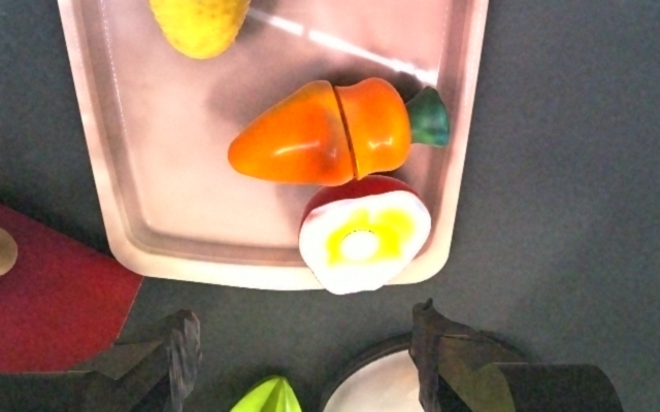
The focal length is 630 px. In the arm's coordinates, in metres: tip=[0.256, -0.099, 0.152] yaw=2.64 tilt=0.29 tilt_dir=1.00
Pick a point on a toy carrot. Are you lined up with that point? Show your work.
Toy carrot: pixel (381, 143)
Where the gripper would land: (316, 212)
Gap right in the picture ≈ 0.023 m
Gap up in the picture ≈ 0.032 m
Picture right, in the arm's axes = (cos(yaw), sin(yaw)) = (cos(2.64), sin(2.64)) = (-0.877, 0.481)
Picture up, in the arm's axes = (-sin(yaw), cos(yaw)) = (-0.481, -0.877)
Move = gap right × picture right + gap up × picture up = 0.023 × (-0.877, 0.481) + 0.032 × (-0.481, -0.877) = (-0.036, -0.017) m
Goal = tip + move = (0.256, -0.099) + (-0.036, -0.017) = (0.220, -0.116) m
Length of the move = √((-0.036)² + (-0.017)²) = 0.040 m
Lined up (within 0.02 m)? 0.040 ≥ 0.02, so no
